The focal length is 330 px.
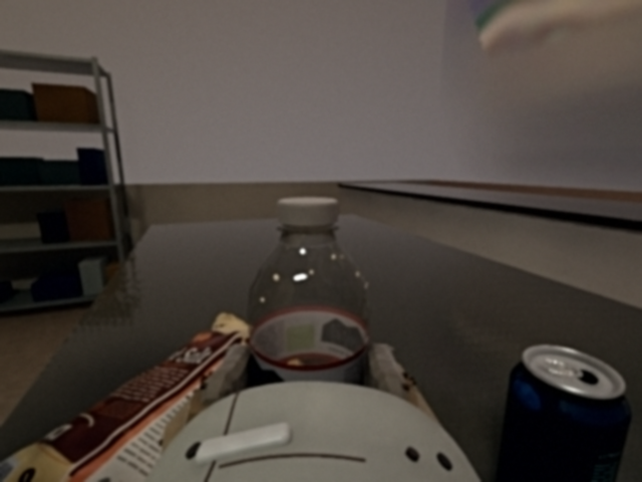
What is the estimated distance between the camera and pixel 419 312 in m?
0.579

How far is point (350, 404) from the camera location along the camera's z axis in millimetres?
66

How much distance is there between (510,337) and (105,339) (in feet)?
1.986

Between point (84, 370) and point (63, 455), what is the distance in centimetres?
21.5

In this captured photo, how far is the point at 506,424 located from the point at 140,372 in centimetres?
40.0

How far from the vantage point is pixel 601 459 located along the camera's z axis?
193 mm

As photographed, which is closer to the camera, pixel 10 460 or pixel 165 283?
pixel 10 460

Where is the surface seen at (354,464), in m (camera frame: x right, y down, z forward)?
(0.005, 0.035, 0.051)

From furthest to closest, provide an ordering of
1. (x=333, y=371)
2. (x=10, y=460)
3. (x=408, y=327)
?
1. (x=408, y=327)
2. (x=10, y=460)
3. (x=333, y=371)

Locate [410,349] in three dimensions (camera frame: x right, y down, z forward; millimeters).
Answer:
(127, 153, 462)

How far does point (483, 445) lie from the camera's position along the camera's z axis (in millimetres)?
304

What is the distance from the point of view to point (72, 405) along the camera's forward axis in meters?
0.353

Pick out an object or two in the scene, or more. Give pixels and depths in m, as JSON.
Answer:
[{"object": "water bottle", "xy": [310, 304], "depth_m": 0.139}, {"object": "dark blue soda can", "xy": [543, 409], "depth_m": 0.203}]

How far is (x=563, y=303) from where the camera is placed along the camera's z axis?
62.0cm

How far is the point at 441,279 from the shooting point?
749mm

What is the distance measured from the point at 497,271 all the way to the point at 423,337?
16.78 inches

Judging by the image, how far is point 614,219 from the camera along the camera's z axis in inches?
43.16
